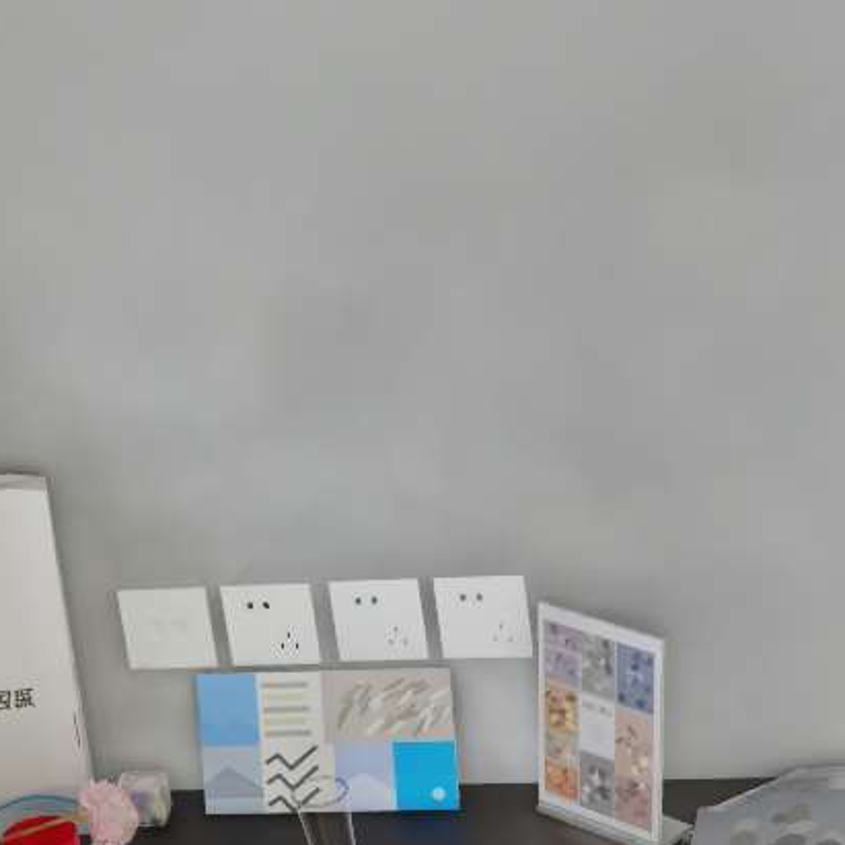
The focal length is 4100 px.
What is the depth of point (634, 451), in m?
3.751
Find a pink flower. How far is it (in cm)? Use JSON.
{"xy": [112, 833], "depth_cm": 378.2}
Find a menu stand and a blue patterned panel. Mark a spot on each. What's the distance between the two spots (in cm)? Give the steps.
Menu stand: pixel (609, 669), depth ≈ 377.2 cm
Blue patterned panel: pixel (245, 735), depth ≈ 393.1 cm
Offset in the image plane ≈ 35.1 cm
Depth offset = 393.1 - 377.2 = 15.9 cm
Straight-line distance = √(offset in the image plane² + depth offset²) = √(35.1² + 15.9²) = 38.5 cm
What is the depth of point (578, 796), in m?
3.852
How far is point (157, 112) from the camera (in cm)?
364.9
